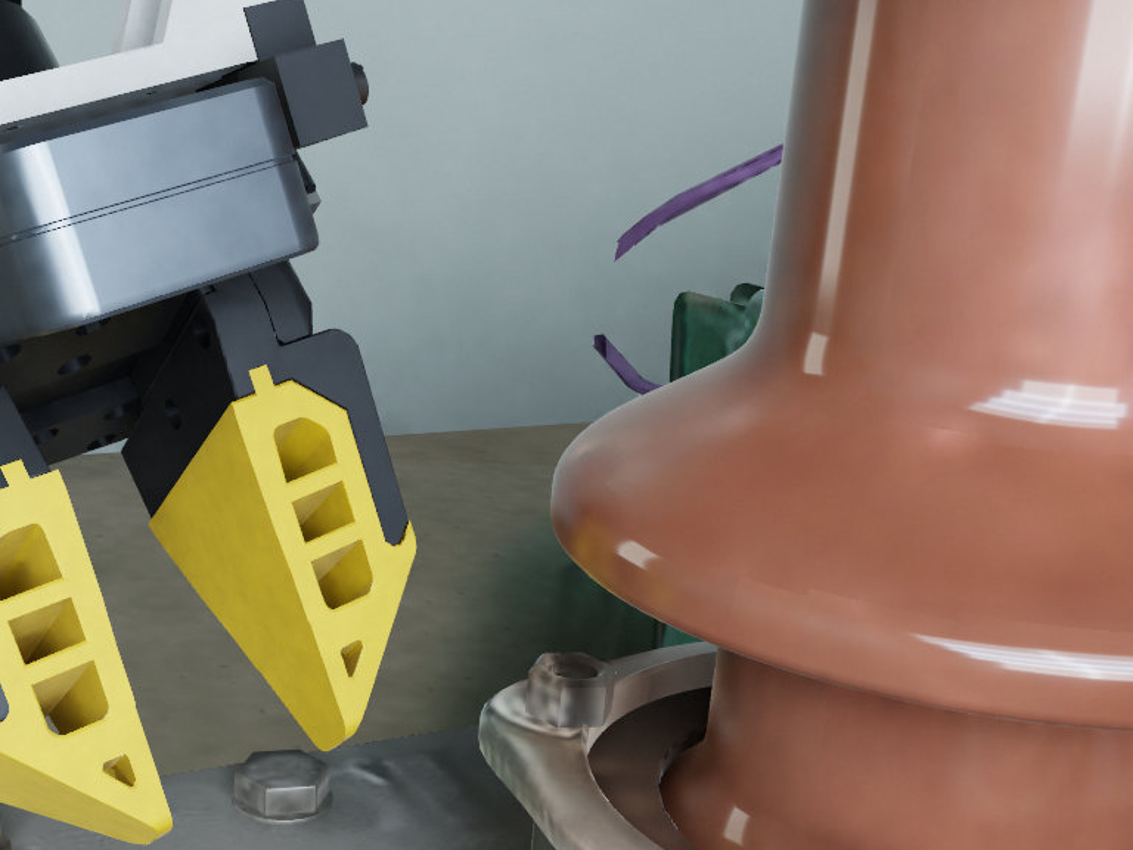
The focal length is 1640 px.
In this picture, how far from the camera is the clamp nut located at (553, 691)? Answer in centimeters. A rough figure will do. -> 29
